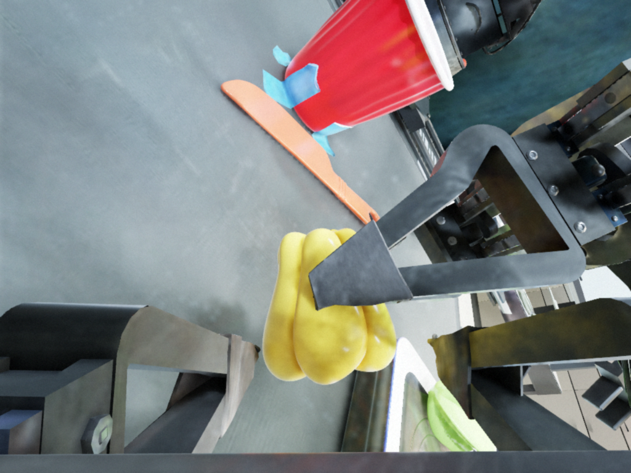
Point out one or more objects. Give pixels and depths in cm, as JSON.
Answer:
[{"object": "red cup", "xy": [352, 77], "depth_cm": 24.2}, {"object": "orange knife", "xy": [307, 148], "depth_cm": 27.3}]

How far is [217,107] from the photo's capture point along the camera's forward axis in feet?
0.663

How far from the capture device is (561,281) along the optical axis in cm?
9.6

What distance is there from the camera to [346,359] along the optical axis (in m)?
0.112

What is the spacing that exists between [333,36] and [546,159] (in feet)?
0.630

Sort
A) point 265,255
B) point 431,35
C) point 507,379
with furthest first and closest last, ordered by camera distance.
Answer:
point 431,35
point 265,255
point 507,379

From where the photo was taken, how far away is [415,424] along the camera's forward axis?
0.692 ft

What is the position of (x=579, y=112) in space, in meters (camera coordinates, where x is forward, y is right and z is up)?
(0.097, 0.075, 0.035)

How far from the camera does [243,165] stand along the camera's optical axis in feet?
0.675

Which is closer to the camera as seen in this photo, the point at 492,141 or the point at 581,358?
the point at 581,358

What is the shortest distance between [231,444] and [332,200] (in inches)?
7.60

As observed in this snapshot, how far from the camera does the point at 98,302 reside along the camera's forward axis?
11.8cm

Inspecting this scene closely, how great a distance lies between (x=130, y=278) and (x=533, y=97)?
810 mm

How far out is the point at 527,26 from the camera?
63.5cm

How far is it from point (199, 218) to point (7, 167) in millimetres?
72

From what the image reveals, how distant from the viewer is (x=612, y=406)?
17.25 inches

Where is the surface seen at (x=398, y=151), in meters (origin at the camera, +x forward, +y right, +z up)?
(0.522, 0.127, 0.130)

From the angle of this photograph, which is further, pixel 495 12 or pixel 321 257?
pixel 495 12
